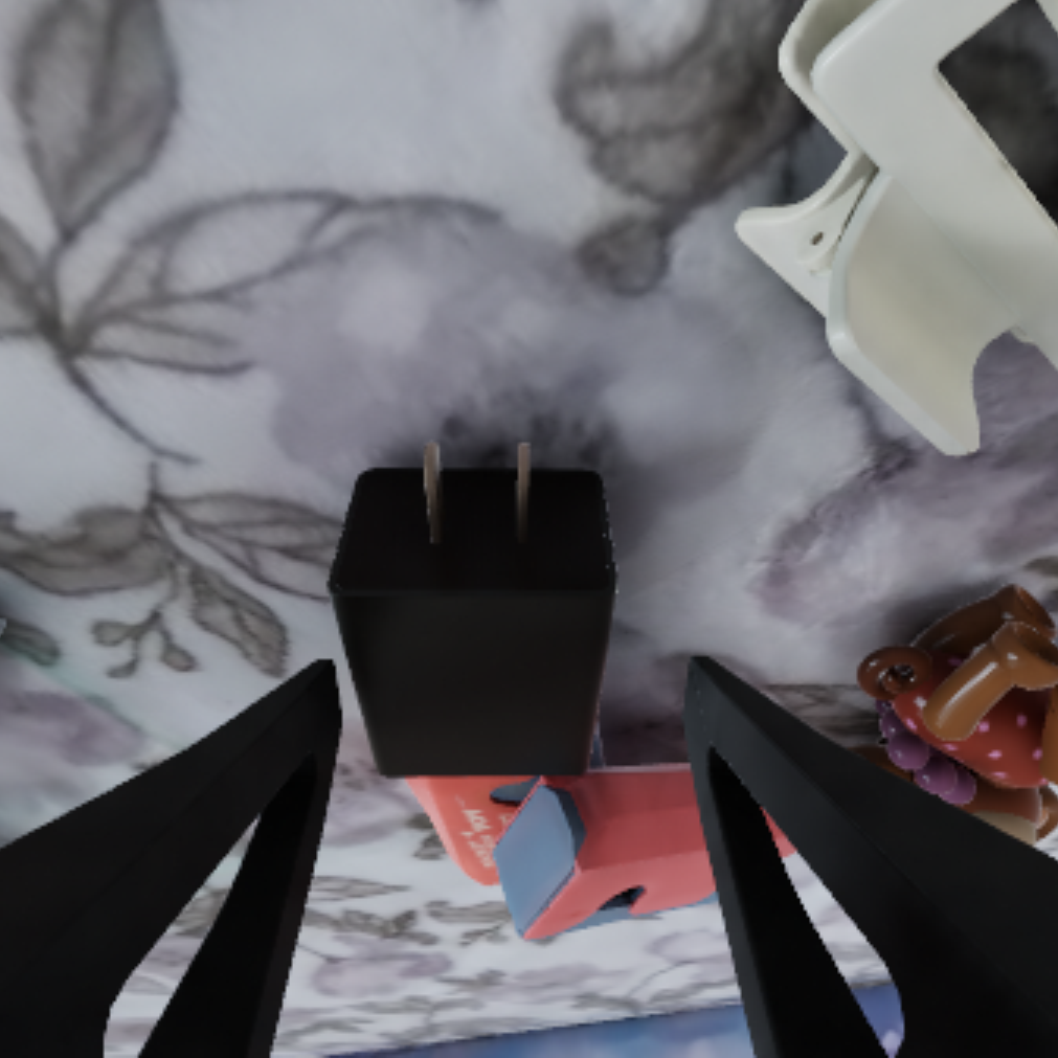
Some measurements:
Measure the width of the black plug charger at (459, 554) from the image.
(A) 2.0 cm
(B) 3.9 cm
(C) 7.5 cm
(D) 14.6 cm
(B)
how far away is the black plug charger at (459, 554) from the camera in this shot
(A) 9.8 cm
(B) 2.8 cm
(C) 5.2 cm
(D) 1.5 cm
(A)
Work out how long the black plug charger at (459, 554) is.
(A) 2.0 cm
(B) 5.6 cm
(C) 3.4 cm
(B)
